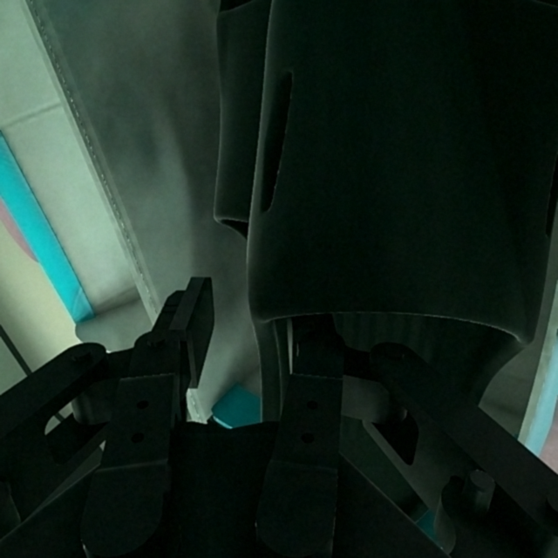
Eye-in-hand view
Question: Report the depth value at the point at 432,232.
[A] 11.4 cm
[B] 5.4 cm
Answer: [A]

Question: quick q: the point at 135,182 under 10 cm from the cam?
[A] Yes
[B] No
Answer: [B]

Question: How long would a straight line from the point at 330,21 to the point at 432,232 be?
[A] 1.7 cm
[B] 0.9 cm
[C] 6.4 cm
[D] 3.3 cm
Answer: [C]

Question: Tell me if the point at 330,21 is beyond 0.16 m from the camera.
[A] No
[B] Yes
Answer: [A]

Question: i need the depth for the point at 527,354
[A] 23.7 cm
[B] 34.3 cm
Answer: [A]

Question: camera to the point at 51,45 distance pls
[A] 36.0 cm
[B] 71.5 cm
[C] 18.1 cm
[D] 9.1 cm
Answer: [C]

